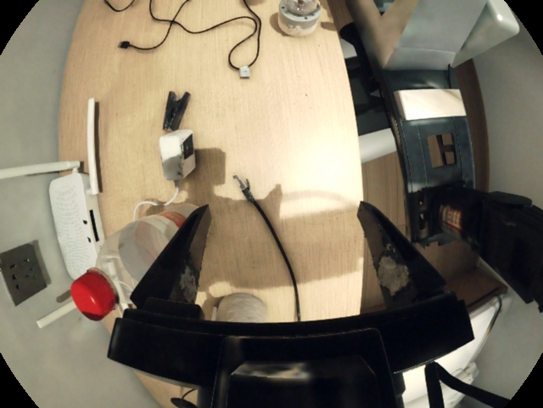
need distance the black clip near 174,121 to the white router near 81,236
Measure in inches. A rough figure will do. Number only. 10
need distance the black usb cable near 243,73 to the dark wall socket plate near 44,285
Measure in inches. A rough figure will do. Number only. 19
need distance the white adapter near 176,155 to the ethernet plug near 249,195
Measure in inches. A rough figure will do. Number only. 4
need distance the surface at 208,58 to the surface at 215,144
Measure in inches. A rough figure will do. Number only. 5
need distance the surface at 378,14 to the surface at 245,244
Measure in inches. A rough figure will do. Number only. 15
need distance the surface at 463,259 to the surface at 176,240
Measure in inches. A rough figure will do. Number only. 73
